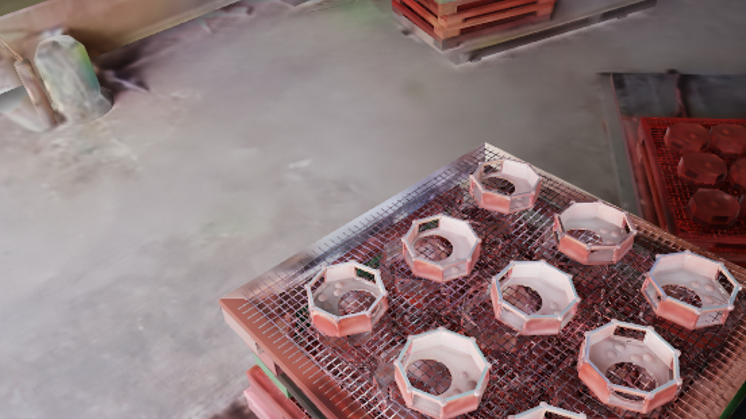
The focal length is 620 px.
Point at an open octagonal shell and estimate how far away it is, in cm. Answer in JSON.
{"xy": [611, 223], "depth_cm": 103.7}
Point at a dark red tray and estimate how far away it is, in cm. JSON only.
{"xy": [654, 131], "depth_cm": 213.8}
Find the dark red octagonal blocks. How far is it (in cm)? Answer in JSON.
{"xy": [719, 139], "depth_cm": 195.9}
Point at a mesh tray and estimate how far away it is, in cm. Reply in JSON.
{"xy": [720, 376], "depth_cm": 81.1}
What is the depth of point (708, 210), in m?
1.726
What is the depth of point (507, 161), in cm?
114.2
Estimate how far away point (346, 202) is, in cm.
235.8
